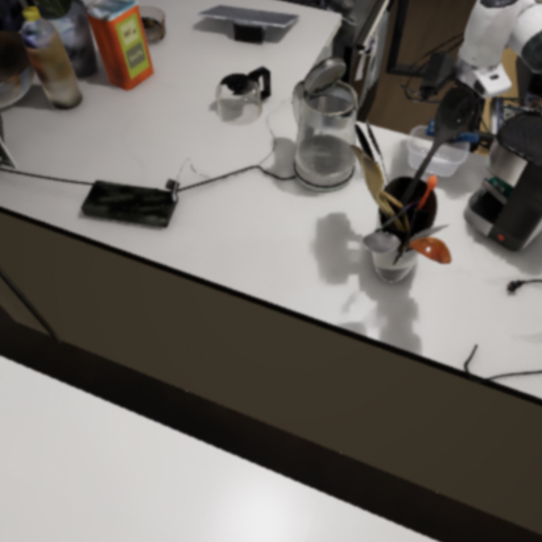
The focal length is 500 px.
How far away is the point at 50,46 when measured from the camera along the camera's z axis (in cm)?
129.5

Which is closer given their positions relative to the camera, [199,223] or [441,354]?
[441,354]

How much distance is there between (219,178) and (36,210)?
1.470 feet

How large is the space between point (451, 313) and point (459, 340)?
6.6 cm

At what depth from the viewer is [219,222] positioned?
3.996ft

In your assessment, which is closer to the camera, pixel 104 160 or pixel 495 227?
pixel 495 227

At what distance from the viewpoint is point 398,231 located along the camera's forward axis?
3.454 feet

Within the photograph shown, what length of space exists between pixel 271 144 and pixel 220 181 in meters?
0.19

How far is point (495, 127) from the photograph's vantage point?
1611 mm

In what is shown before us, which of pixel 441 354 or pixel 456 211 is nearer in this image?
pixel 441 354

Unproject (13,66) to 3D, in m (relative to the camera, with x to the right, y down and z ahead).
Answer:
(-0.762, -0.609, 1.531)

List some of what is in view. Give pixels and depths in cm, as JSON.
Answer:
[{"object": "glass kettle", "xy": [321, 149], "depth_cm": 115.9}]

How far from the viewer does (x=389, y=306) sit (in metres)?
1.08

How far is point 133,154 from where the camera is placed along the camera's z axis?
134.9 cm

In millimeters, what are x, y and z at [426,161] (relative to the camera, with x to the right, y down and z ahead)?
(337, -236, 1069)

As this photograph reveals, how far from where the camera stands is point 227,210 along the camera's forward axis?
48.75 inches

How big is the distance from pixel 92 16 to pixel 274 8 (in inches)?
26.60

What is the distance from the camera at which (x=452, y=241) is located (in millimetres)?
1172
